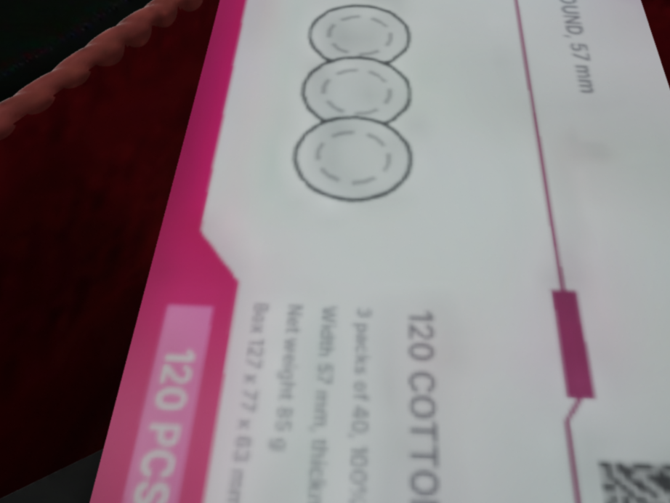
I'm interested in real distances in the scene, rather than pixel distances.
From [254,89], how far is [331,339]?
0.155 feet

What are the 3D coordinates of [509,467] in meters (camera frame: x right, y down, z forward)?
(0.019, 0.024, 0.076)

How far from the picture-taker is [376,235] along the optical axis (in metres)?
0.096

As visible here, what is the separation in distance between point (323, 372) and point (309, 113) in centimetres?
4.5

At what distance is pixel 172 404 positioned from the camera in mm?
81

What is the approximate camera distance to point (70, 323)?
0.598ft

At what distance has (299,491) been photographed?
0.075 metres

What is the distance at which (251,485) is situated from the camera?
0.075 m

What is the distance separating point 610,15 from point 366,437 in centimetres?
9.1

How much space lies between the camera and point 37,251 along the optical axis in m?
0.166

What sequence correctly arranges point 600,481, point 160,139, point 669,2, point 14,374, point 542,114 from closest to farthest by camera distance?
point 600,481
point 542,114
point 14,374
point 160,139
point 669,2

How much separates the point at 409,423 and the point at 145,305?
0.117ft

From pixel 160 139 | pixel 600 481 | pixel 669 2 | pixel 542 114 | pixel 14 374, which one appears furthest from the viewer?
pixel 669 2

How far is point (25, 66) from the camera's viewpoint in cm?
74.9

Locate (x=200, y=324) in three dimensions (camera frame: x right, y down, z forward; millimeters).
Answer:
(-17, 9, 87)

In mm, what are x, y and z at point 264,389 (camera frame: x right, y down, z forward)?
(-8, 16, 82)

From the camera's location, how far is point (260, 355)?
85mm

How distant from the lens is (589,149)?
105 mm

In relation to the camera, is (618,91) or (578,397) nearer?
(578,397)

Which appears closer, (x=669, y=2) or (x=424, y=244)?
(x=424, y=244)

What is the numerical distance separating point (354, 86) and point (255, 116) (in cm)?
1.7
